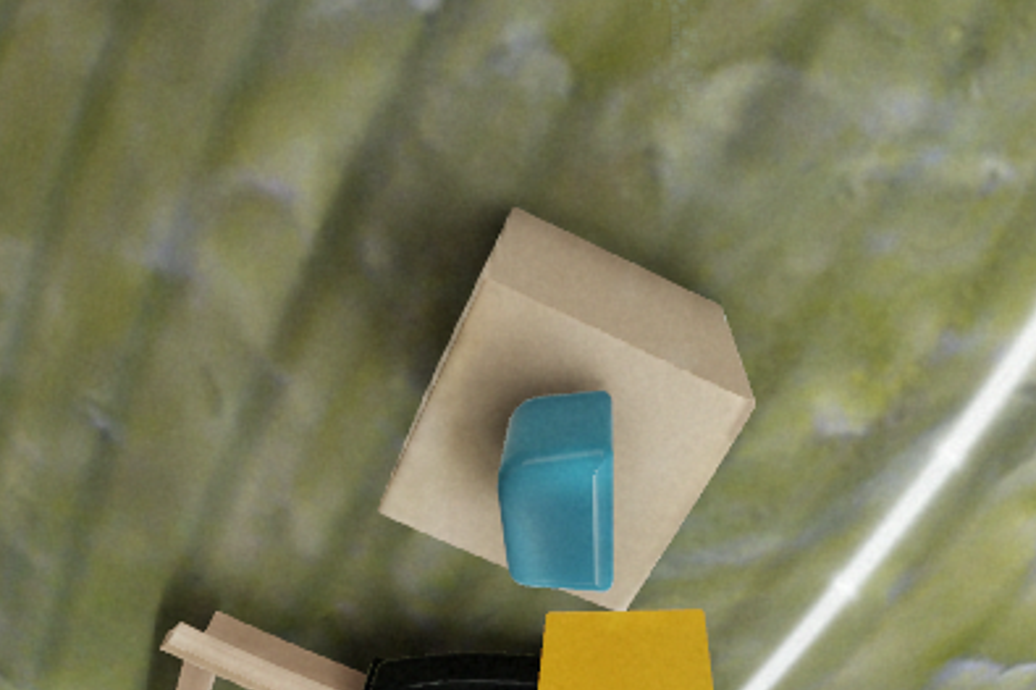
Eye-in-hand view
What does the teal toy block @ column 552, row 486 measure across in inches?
0.8 inches.

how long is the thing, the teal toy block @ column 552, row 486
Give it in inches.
1.5 inches.

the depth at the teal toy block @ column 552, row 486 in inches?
6.3 inches.

